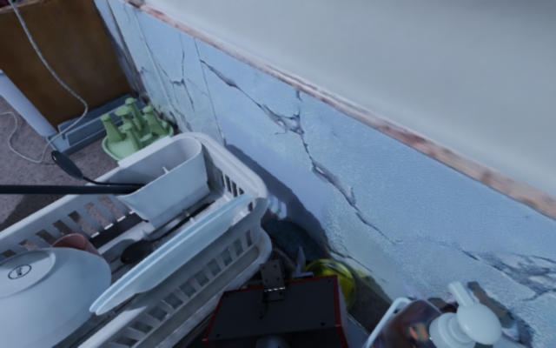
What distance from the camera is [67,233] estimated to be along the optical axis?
0.540m

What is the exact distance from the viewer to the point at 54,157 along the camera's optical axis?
0.343 meters

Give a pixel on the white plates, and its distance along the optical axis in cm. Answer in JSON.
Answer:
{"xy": [226, 212], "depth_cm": 28.3}

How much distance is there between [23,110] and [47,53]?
20.2 cm

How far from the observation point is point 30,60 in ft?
1.813

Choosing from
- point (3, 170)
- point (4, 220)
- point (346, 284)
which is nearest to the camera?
point (346, 284)

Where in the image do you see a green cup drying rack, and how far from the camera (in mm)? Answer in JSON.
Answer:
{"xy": [129, 143], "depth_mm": 689}

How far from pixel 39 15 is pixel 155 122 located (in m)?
0.278

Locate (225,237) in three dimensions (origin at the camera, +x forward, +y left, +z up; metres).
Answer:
(0.337, 0.065, -0.079)

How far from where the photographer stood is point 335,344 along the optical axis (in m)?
0.281

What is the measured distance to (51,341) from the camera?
269mm

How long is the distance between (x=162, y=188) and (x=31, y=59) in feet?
1.416

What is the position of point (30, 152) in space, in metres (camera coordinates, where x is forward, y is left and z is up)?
(0.704, 0.642, 0.055)

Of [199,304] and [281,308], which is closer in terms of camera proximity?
[281,308]

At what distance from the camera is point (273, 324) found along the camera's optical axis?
0.298m

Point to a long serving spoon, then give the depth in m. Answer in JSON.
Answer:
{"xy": [126, 190], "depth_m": 0.397}

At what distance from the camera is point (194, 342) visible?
411 millimetres

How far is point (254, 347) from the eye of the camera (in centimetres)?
30.1

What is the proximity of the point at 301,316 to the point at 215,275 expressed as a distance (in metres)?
0.162

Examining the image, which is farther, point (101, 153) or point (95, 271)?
point (101, 153)

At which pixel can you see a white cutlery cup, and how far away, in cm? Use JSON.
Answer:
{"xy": [186, 183], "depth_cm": 45.6}
